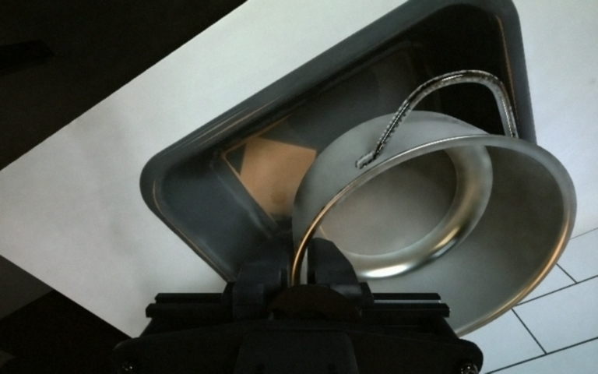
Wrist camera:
### As seen in the photo, which lies farther from the camera: the point at (198, 309) or the silver pot at (500, 227)?
Of the pair the point at (198, 309) and the silver pot at (500, 227), the one farther out is the silver pot at (500, 227).

### Please determine how far apart the point at (568, 68) and the silver pot at (500, 227) are. I need it in centimetres.
The 3D distance between the point at (568, 68) and the silver pot at (500, 227) comes to 10.5 cm.

### Determine the additional camera distance of the point at (383, 288) over the point at (159, 354). I need it in centimetres.
Depth-wise, the point at (383, 288) exceeds the point at (159, 354) by 10.8 cm.

### Distance from camera to the point at (201, 335): does it exceed 4.3 cm? Yes or no?
yes

### How far apart are the point at (78, 139) and the point at (396, 143) in real space, point to point (centimetres)?
The point at (78, 139) and the point at (396, 143) are 17.9 cm apart.

### Calculate the distance from the point at (159, 354) to the point at (198, 309). I need it in centimetres.
The straight-line distance between the point at (159, 354) and the point at (198, 309) is 1.8 cm.

